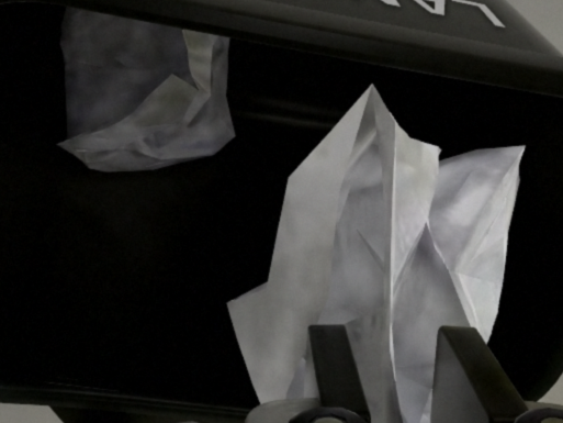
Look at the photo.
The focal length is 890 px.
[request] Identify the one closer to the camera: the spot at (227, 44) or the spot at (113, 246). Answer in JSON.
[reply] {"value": "spot at (113, 246)"}
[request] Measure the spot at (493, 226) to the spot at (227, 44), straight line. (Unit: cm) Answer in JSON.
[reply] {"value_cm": 18.2}
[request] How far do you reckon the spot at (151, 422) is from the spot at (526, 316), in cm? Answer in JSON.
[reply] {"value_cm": 11.7}
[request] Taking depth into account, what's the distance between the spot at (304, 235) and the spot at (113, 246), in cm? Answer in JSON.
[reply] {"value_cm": 14.3}
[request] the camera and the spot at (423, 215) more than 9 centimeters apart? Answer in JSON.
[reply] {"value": true}
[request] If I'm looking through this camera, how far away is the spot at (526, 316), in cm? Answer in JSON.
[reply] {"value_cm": 27.5}
